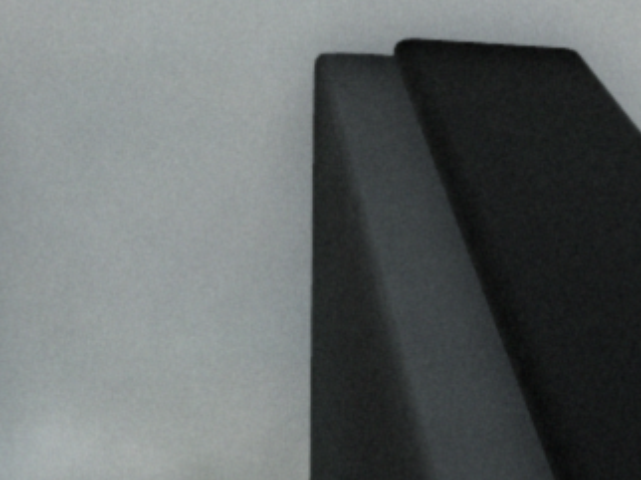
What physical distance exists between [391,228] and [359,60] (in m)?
0.014

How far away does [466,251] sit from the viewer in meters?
0.045

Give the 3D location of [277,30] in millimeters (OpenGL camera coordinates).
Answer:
(-2, 8, -59)

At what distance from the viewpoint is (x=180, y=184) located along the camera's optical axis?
0.066 metres

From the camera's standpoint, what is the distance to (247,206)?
0.066 meters

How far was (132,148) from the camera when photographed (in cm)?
6.5

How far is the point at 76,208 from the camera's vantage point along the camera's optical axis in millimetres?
68

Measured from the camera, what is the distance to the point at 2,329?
0.247ft

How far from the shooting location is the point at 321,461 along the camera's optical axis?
0.063 m

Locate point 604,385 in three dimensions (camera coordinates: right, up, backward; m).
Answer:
(0.007, -0.003, -0.037)

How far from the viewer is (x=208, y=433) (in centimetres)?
7.9

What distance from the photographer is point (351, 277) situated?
49 millimetres

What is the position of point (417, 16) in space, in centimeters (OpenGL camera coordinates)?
(0.4, 0.8, -5.7)
